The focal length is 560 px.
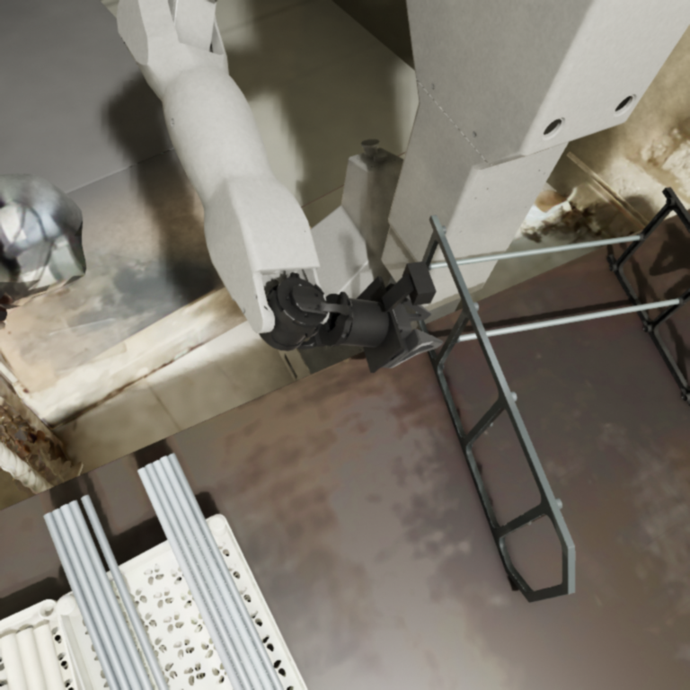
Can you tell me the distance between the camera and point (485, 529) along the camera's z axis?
2.469 feet

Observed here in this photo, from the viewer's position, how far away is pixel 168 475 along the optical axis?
2.055 feet

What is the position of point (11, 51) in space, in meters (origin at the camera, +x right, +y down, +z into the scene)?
(-1.109, -0.975, 1.871)

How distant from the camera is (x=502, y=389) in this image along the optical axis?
65.6 centimetres

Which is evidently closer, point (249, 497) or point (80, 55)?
point (249, 497)

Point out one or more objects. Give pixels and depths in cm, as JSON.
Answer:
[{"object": "white plastic tube", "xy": [45, 652], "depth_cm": 58.6}, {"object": "off-white plastic tray", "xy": [149, 557], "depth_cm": 61.9}, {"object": "silver metal rod", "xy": [135, 686], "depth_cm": 54.2}]

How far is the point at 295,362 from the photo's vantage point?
1.476 metres

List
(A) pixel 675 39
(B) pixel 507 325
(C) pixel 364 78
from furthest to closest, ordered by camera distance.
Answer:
(C) pixel 364 78 → (B) pixel 507 325 → (A) pixel 675 39

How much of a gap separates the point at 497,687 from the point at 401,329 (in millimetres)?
438

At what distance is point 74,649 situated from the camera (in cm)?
55.5

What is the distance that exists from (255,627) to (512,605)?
13.05 inches

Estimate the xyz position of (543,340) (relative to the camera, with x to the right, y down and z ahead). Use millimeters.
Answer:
(320, -7, 911)

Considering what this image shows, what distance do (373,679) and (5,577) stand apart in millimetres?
447

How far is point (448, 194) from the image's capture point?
2.821ft

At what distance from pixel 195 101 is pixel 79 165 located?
1.212 metres

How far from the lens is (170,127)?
2.206 feet

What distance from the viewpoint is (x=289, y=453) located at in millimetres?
773

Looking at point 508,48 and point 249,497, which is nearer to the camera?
point 508,48
